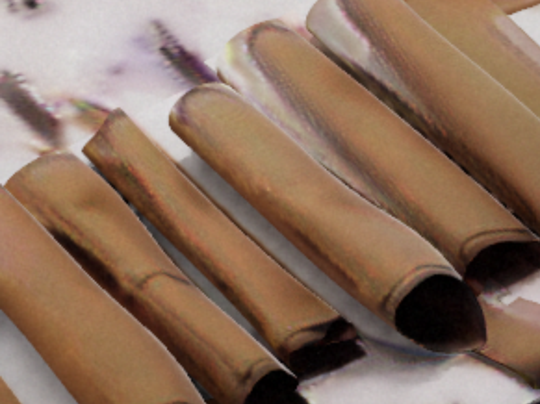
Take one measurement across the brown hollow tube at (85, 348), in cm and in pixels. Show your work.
Real span ≈ 7.8 cm
Edges: (57, 377), (125, 309)
Span in pixels = sqrt((125 - 57)^2 + (377 - 309)^2) = 96 px
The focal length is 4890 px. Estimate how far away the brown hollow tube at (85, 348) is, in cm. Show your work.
Distance from the camera = focal length * real span / span in pixels = 4890 * 7.8 / 96 = 397.3 cm
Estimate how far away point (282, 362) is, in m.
4.086
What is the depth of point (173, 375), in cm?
395.6
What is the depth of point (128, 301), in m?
4.059
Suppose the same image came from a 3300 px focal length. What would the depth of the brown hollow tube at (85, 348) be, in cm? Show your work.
Distance from the camera = focal length * real span / span in pixels = 3300 * 7.8 / 96 = 268.1 cm
